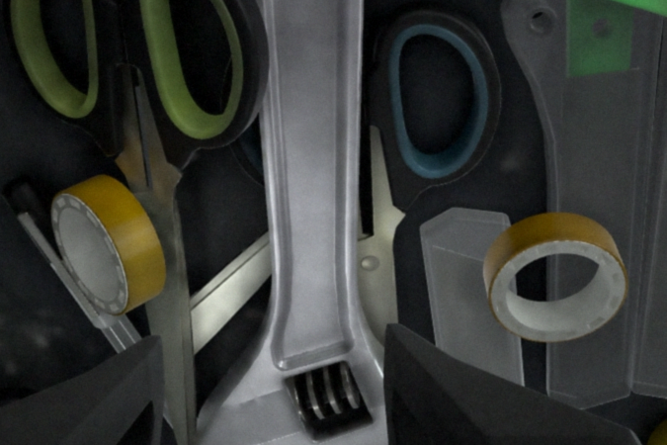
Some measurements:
Operator: The blue handled scissors at [392, 190]: still ahead of the fingertips after they advance 5 cm in the direction they face? True or false?
Robot: true
Operator: In image space from the wrist cam, does the gripper go up or down toward the blue handled scissors at [392, 190]?
Robot: up
Operator: Need the left-right offset of the blue handled scissors at [392, 190] wrt the fingertips. In cm, please.
Robot: right by 3.0 cm
Operator: Is the gripper to the left of the cutter knife at [592, 144] in the image? True or false?
Robot: true
Operator: For this image, determine the depth of the small tape roll at [114, 277]. In cm, please.
Robot: 24.4 cm
Operator: What's the along-axis gap between the gripper tips and the cutter knife at [592, 144] in cm?
Robot: 5.5 cm
